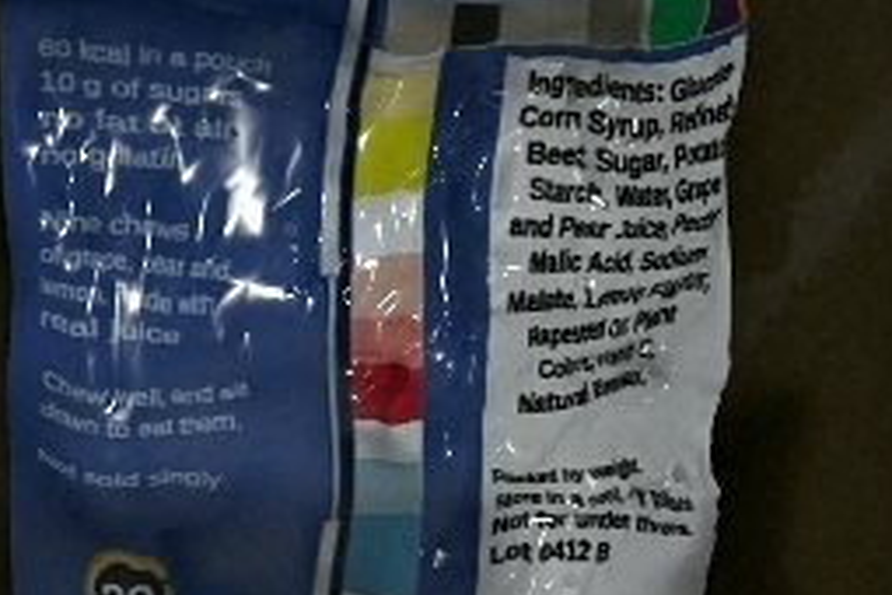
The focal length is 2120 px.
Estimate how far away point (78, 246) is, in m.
0.178
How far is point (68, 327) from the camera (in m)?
0.179
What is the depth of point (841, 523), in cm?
20.3
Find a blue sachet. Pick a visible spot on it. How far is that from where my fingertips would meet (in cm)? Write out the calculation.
Where the fingertips would meet: at (394, 368), depth ≈ 17.5 cm
Blue sachet: at (473, 218), depth ≈ 17.6 cm
Ahead = object depth - fingertip depth = 17.6 - 17.5 = 0.1 cm
Right of the fingertips ≈ 0.7 cm
Down from the fingertips ≈ -1.2 cm
Total distance = √(ahead² + right² + down²) = √(0.1² + 0.7² + (-1.2)²) = 1.4 cm
